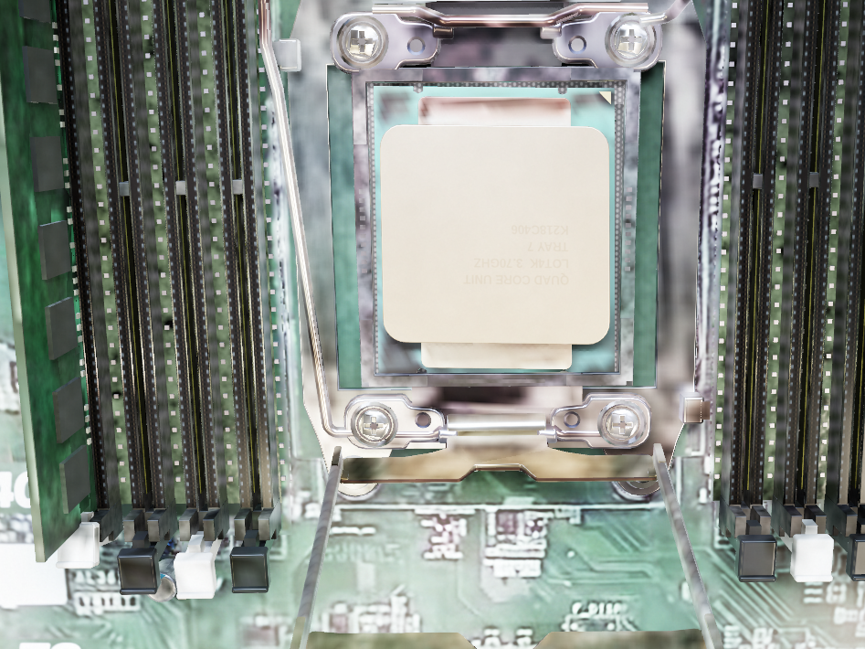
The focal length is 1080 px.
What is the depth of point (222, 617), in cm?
22.1
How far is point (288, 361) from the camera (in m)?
0.21
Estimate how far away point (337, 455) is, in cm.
19.6
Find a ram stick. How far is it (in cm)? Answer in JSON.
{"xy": [23, 105], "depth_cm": 17.9}
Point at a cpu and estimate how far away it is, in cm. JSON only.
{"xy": [464, 222], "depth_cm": 19.9}
